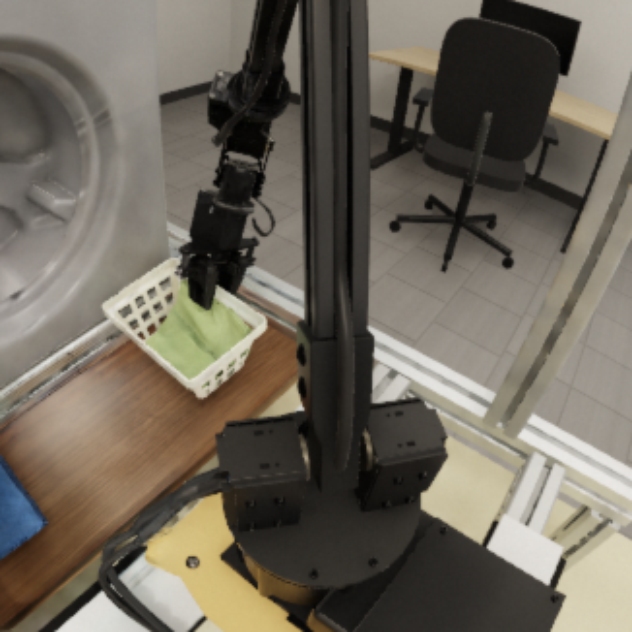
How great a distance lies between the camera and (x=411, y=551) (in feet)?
0.80

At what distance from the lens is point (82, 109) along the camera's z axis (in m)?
0.37

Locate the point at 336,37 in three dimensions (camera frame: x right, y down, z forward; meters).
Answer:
(0.007, -0.090, 0.141)

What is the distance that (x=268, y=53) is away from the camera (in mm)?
253

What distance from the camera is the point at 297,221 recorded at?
7.787 feet

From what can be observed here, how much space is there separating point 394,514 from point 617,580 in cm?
47.0

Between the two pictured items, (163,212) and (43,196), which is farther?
(163,212)

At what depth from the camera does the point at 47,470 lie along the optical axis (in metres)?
0.38

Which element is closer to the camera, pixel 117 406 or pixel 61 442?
pixel 61 442

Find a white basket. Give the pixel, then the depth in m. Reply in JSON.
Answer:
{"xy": [233, 301], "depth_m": 0.469}

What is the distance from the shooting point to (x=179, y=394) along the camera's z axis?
0.47 metres

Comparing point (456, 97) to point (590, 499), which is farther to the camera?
point (456, 97)

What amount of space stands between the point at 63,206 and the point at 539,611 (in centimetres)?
50.6

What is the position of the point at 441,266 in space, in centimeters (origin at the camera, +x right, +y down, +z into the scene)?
(57.9, -22.8, 220.8)

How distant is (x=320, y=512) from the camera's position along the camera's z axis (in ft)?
0.72

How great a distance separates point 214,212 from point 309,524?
0.30 m

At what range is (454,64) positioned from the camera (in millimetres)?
1643

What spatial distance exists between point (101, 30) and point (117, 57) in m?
0.03
